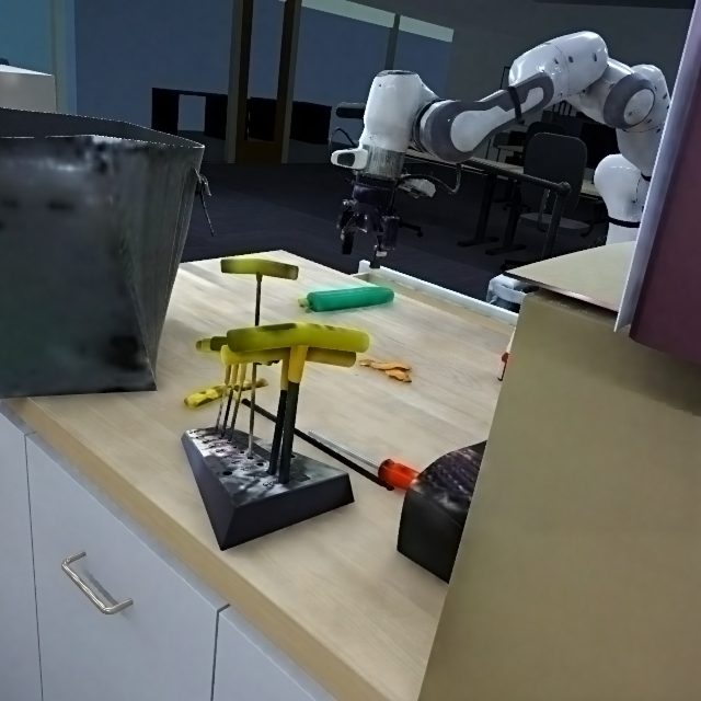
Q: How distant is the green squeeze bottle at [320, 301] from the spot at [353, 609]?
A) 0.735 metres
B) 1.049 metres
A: A
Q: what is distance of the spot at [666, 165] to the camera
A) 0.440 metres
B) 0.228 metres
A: B
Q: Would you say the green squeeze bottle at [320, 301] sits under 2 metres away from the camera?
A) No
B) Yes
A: B
